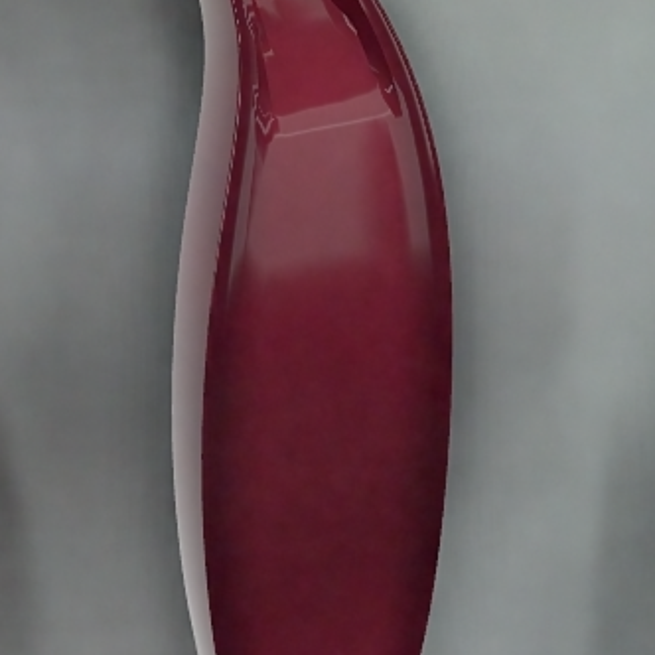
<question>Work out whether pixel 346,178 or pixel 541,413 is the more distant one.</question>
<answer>pixel 541,413</answer>
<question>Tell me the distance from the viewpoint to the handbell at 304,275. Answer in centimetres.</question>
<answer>7.2 cm</answer>
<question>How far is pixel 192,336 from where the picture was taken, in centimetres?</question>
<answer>7.5 cm</answer>
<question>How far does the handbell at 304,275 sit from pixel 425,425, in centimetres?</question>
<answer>1.5 cm</answer>
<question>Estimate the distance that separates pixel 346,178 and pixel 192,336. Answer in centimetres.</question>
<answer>1.5 cm</answer>
